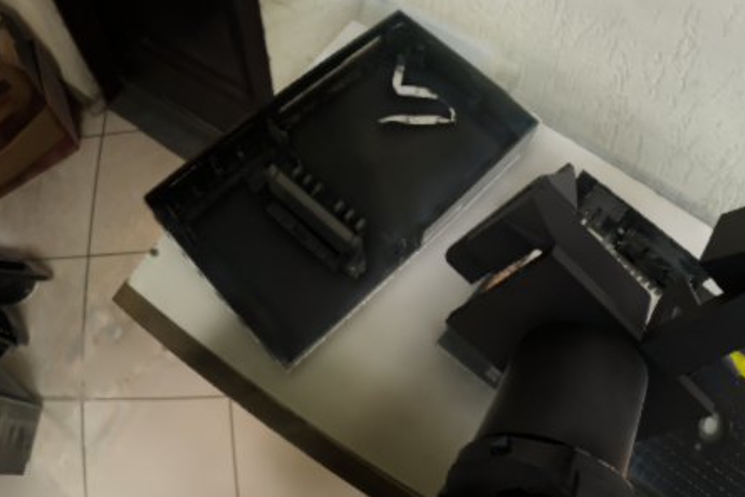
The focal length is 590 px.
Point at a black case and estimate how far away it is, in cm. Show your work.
Pixel: (215, 204)
Endpoints: (211, 288), (465, 59)
Apparent span = √((465 - 211)² + (288 - 59)²) = 342 px
Actual span ≈ 31.6 cm
Distance from the camera = focal length × actual span / apparent span = 590 × 31.6 / 342 = 54.5 cm
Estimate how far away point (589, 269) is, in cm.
21.1
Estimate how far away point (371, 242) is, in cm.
49.8
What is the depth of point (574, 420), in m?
0.172
